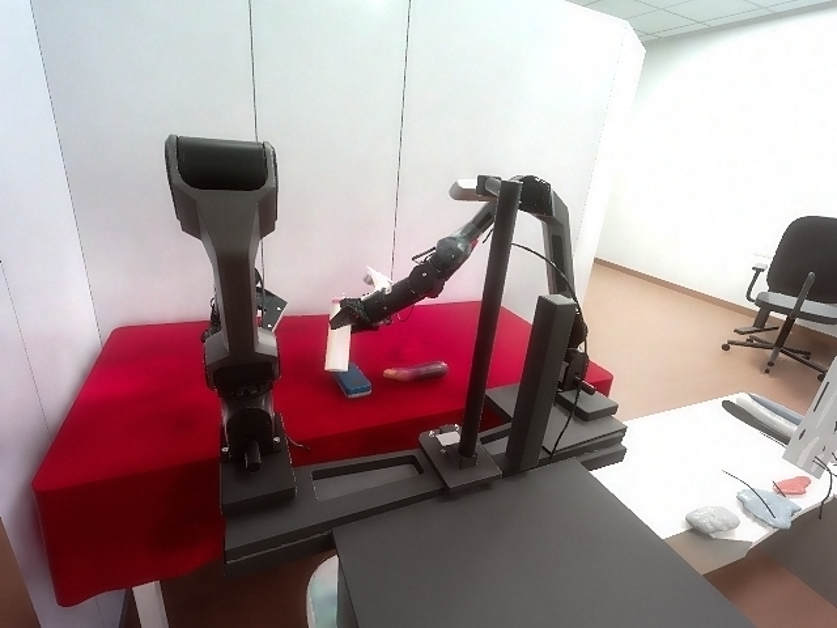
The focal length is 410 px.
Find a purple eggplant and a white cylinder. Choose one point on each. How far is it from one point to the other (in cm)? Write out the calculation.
Purple eggplant: at (413, 376), depth ≈ 94.0 cm
White cylinder: at (334, 351), depth ≈ 87.9 cm
Offset in the image plane ≈ 18.2 cm
Depth offset = 94.0 - 87.9 = 6.1 cm
Total distance = √(offset in the image plane² + depth offset²) = √(18.2² + 6.1²) = 19.2 cm
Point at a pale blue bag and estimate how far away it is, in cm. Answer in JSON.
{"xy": [757, 505], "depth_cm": 120.9}
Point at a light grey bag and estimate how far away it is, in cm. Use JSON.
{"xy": [709, 518], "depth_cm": 111.8}
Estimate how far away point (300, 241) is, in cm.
121.0
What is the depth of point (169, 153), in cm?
37.1
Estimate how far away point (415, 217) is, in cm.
133.4
